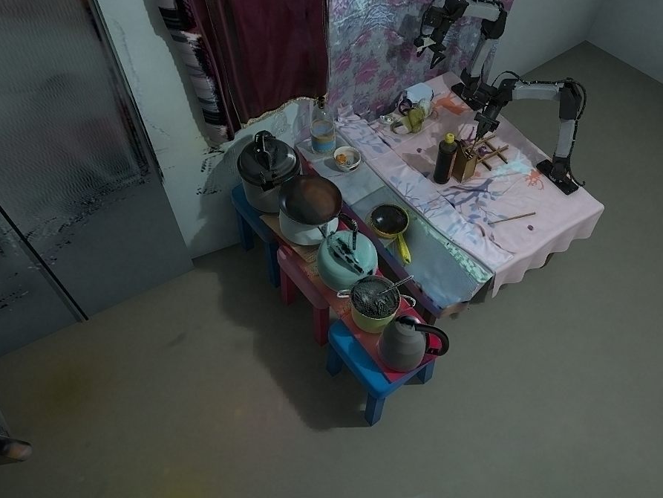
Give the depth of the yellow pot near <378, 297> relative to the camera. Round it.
1.7 metres
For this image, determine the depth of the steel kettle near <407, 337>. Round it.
1.6 metres
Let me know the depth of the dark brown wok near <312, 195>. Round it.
2.0 metres
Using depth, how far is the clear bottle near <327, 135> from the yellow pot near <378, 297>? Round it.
0.8 metres
